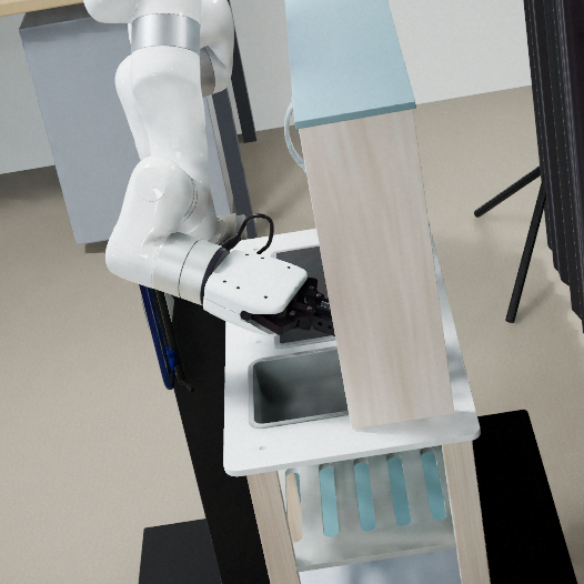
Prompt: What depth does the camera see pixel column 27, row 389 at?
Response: The depth of pixel column 27, row 389 is 3.60 m.

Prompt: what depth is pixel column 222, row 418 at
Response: The distance between the lens and pixel column 222, row 418 is 2.57 m.

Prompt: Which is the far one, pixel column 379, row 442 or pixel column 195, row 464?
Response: Of pixel column 379, row 442 and pixel column 195, row 464, the one with the larger depth is pixel column 195, row 464.

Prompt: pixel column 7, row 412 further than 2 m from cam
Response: Yes

